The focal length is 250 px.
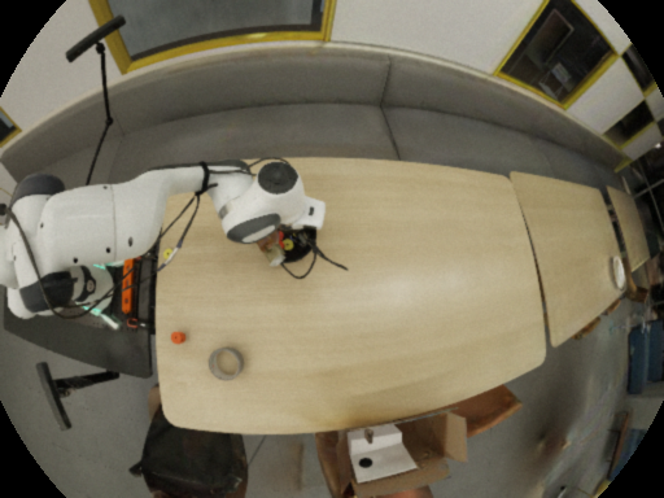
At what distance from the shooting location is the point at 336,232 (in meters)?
0.794

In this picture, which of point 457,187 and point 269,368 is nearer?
point 269,368

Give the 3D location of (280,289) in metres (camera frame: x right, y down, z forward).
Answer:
(-0.150, 0.120, 0.721)

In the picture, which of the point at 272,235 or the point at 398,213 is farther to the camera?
the point at 398,213

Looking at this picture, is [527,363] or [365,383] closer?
[365,383]

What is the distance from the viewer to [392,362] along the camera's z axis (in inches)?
27.47

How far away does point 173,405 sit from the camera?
1.855 feet

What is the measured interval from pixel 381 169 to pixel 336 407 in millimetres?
823

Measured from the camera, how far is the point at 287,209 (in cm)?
45.6

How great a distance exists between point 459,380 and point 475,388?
0.086 m

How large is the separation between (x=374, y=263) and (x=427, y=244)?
0.212 metres

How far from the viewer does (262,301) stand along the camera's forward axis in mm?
704

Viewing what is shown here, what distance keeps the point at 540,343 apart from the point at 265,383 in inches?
43.74

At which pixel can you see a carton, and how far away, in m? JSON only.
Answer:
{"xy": [433, 468], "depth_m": 0.556}

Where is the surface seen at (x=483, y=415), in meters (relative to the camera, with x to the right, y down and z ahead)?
(0.618, 0.682, 0.737)

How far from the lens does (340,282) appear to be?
2.462 feet

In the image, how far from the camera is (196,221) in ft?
2.443

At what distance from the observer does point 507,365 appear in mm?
734
